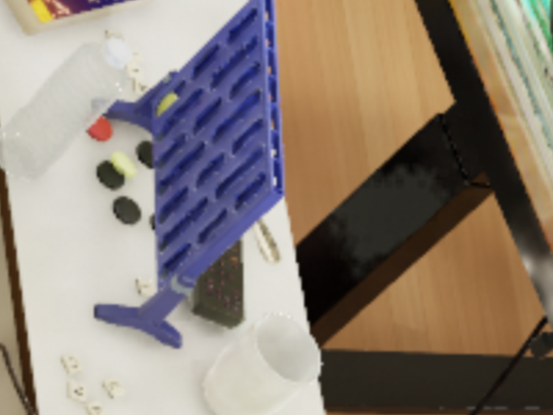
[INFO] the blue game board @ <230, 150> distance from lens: 3.6m
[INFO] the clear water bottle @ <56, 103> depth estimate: 3.6m
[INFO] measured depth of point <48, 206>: 3.6m
